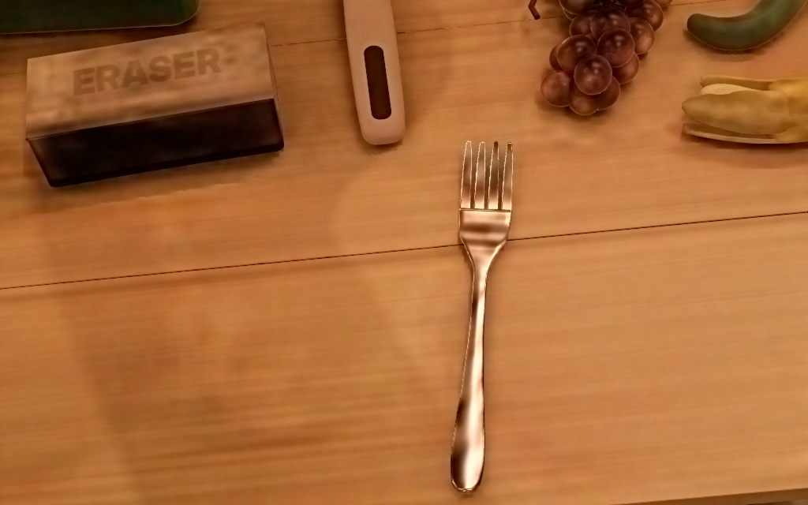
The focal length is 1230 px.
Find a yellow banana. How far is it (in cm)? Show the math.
Pixel: (781, 122)
Edge pixels: (744, 142), (745, 78)
Size in the image = √((745 - 744)² + (142 - 78)²) = 64 px
Real size ≈ 3.3 cm
Distance from the camera = focal length · real size / size in the image = 1230 · 3.3 / 64 = 63.4 cm
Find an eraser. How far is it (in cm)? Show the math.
Pixel: (107, 133)
Edge pixels: (26, 125), (276, 85)
Size in the image = √((276 - 26)² + (125 - 85)²) = 253 px
Real size ≈ 12.9 cm
Distance from the camera = focal length · real size / size in the image = 1230 · 12.9 / 253 = 62.7 cm
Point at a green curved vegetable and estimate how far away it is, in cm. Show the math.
Pixel: (779, 15)
Edge pixels: (694, 36), (796, 16)
Size in the image = √((796 - 694)² + (36 - 16)²) = 104 px
Real size ≈ 5.7 cm
Distance from the camera = focal length · real size / size in the image = 1230 · 5.7 / 104 = 67.4 cm
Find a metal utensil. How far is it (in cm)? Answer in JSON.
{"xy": [486, 226], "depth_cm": 62.1}
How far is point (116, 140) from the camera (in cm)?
63.2
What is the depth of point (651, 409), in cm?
56.1
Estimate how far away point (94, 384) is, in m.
0.588
